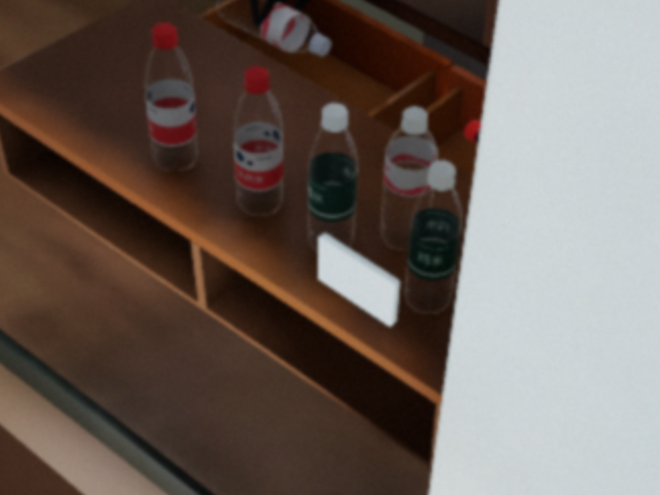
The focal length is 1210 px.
Operator: Quick one: depth of the spot at pixel x=265, y=157?
Robot: 5.2 feet.
Operator: How far off is the green label water bottle at x=434, y=204 from whoever took this picture?
Robot: 4.6 feet.
Operator: the depth at the wall socket at x=373, y=298?
Robot: 4.7 feet.
Operator: Report the depth value at the spot at pixel x=471, y=62.
Robot: 6.7 feet.
Operator: How far off is the red cap water bottle at x=170, y=111 from whoever took this picture?
Robot: 5.3 feet.
Operator: Depth ordering question: the spot at pixel x=404, y=47 in front of the spot at pixel x=314, y=190 relative to the camera? (yes/no)
Robot: No.
